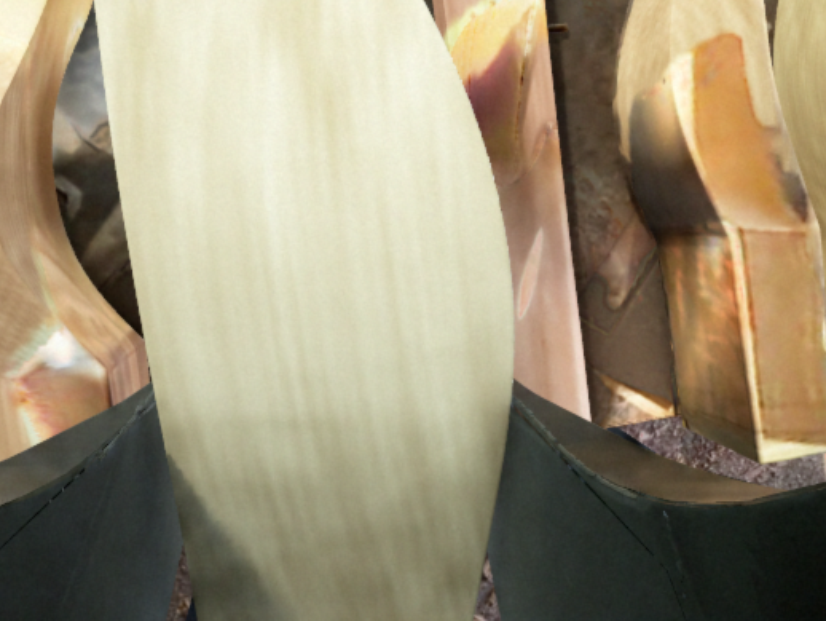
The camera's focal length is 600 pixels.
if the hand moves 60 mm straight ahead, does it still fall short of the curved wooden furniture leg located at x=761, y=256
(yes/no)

Yes

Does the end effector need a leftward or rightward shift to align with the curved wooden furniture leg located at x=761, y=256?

Right

